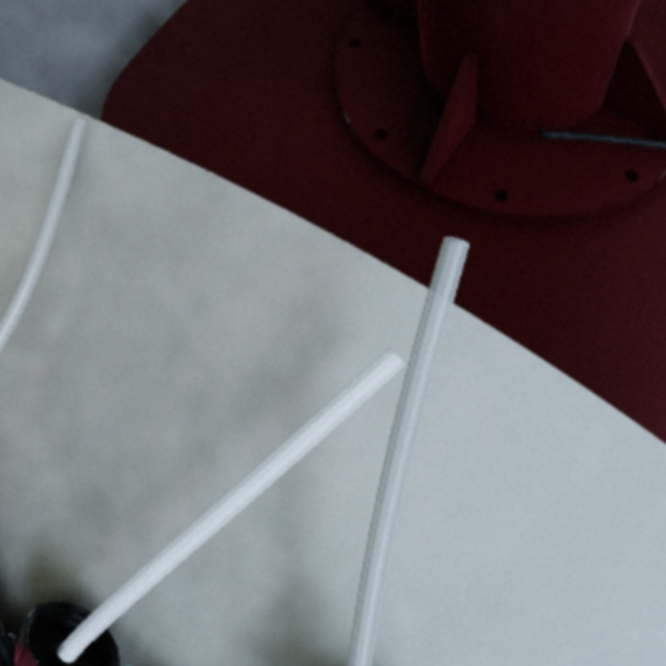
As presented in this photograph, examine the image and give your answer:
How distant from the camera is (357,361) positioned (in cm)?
16.9

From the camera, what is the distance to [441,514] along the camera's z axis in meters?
0.154

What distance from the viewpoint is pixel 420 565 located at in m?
0.151

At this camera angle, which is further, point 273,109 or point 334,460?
point 273,109

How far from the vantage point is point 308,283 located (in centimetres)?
17.9

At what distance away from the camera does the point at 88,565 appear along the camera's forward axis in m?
0.169

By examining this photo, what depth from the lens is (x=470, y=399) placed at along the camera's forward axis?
16.0 centimetres

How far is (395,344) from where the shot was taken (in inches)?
6.64

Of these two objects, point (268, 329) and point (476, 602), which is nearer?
point (476, 602)

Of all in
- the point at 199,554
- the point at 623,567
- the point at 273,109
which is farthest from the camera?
the point at 273,109

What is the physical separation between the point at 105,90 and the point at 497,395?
0.591 m

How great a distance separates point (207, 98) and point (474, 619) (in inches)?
15.70

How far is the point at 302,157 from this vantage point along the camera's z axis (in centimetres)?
38.9

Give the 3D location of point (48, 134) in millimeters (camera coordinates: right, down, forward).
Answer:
(-116, -86, 220)

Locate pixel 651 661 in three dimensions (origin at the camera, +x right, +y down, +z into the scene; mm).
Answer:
(90, 89, 131)

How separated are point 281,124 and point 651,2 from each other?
0.308 metres

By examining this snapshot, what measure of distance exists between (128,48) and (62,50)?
0.079m

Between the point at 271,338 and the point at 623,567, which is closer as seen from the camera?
the point at 623,567

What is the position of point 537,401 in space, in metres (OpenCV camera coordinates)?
(0.056, 0.018, 0.157)

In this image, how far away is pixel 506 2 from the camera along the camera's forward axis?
0.825 ft

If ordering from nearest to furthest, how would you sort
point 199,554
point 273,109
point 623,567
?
1. point 623,567
2. point 199,554
3. point 273,109

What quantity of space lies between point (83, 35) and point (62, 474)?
0.530m

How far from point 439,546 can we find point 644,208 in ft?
0.940
